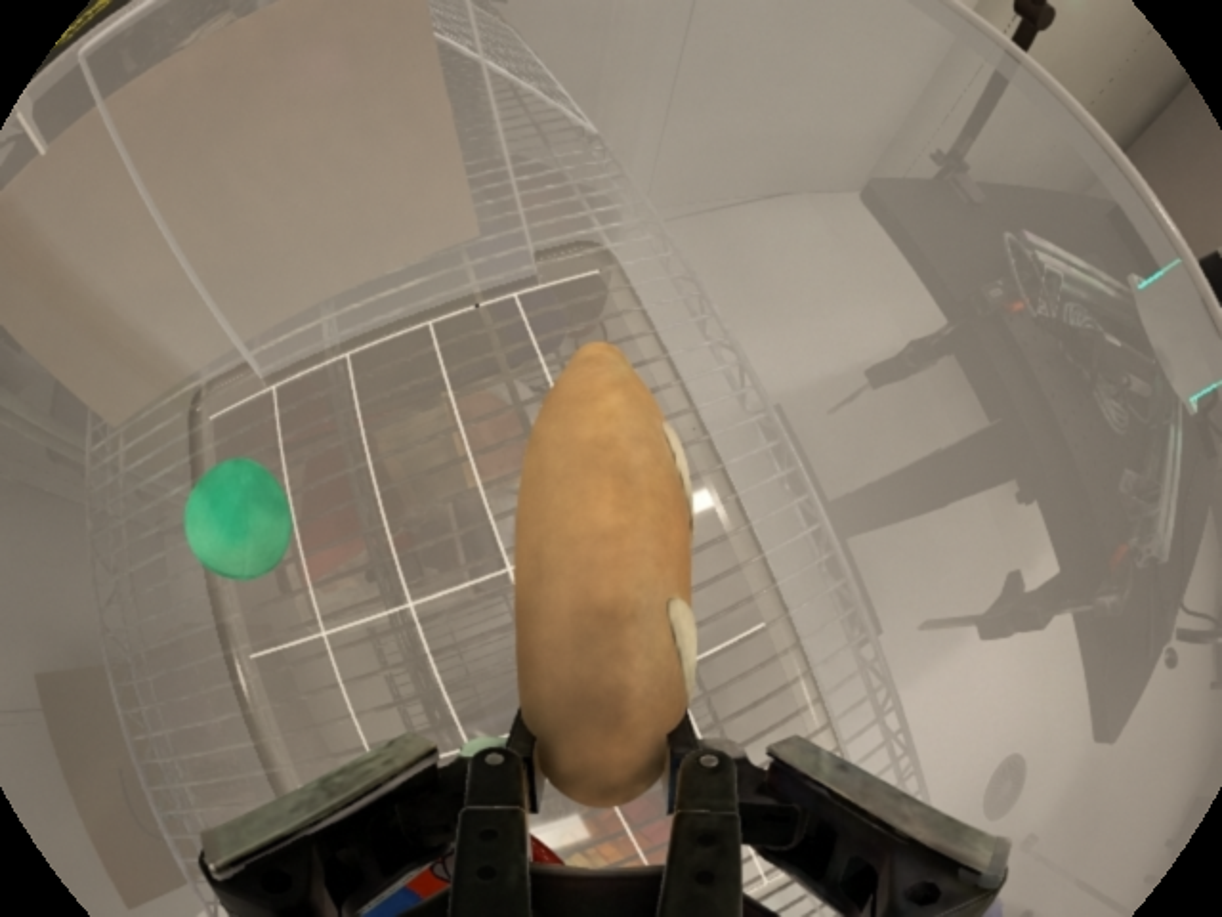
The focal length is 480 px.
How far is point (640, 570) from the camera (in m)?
0.109
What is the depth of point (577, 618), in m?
0.104
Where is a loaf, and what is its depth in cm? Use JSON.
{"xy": [600, 457], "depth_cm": 11.5}
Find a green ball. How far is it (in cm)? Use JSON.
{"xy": [258, 528], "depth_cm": 19.7}
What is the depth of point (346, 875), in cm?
6.0
